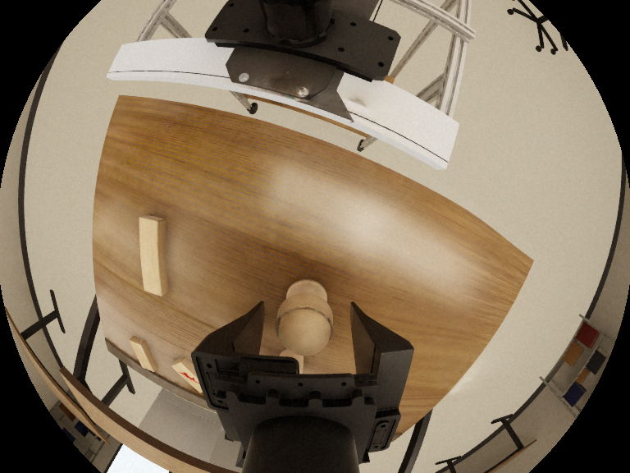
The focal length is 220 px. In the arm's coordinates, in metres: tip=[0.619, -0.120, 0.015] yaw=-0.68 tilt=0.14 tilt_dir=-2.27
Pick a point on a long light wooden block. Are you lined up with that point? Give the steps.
Long light wooden block: at (154, 254)
Where the gripper would land: (307, 298)
Gap right in the picture ≈ -0.167 m
Gap up in the picture ≈ 0.038 m
Picture right, in the arm's axes = (cos(yaw), sin(yaw)) = (cos(-0.68), sin(-0.68)) = (0.778, -0.629)
Picture up, in the arm's axes = (-sin(yaw), cos(yaw)) = (0.629, 0.778)
Move = gap right × picture right + gap up × picture up = -0.167 × (0.778, -0.629) + 0.038 × (0.629, 0.778) = (-0.106, 0.135) m
Target = tip + move = (0.619, -0.120) + (-0.106, 0.135) = (0.513, 0.015) m
Length of the move = √((-0.106)² + 0.135²) = 0.172 m
Lined up (within 0.02 m)? 0.172 ≥ 0.02, so no
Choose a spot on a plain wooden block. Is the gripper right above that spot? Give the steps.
Plain wooden block: at (147, 359)
Where the gripper would land: (307, 298)
Gap right in the picture ≈ -0.257 m
Gap up in the picture ≈ -0.141 m
Picture right, in the arm's axes = (cos(yaw), sin(yaw)) = (cos(-0.68), sin(-0.68)) = (0.778, -0.629)
Picture up, in the arm's axes = (-sin(yaw), cos(yaw)) = (0.629, 0.778)
Move = gap right × picture right + gap up × picture up = -0.257 × (0.778, -0.629) + (-0.141) × (0.629, 0.778) = (-0.289, 0.052) m
Target = tip + move = (0.619, -0.120) + (-0.289, 0.052) = (0.330, -0.068) m
Length of the move = √((-0.289)² + 0.052²) = 0.294 m
Lined up (within 0.02 m)? 0.294 ≥ 0.02, so no
